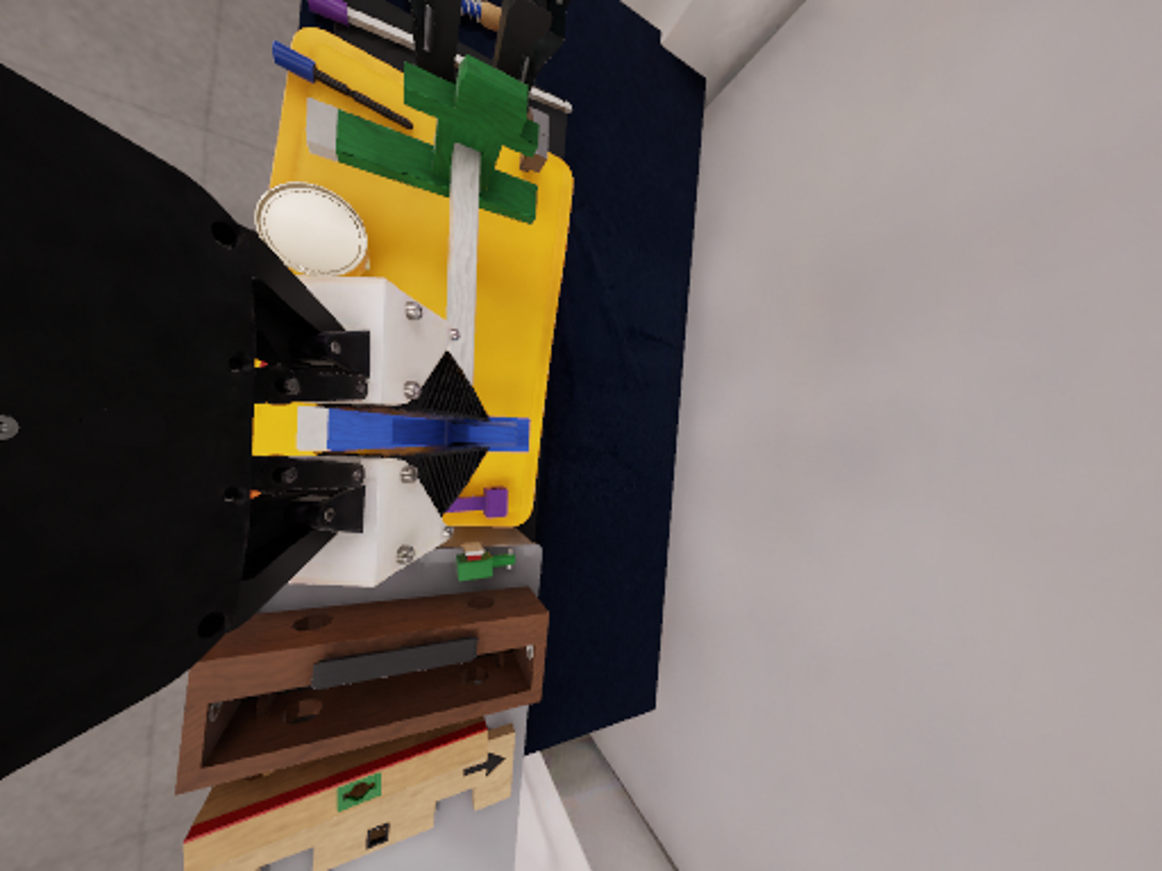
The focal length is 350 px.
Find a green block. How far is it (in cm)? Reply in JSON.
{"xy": [482, 568], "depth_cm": 35.9}
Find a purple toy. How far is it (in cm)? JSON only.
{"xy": [495, 497], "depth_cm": 37.1}
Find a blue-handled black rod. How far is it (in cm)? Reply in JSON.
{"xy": [282, 57], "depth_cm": 29.1}
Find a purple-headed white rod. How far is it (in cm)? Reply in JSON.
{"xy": [348, 17], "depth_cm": 40.9}
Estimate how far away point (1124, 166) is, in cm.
28.5
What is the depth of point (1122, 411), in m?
0.281
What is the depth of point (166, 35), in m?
0.874
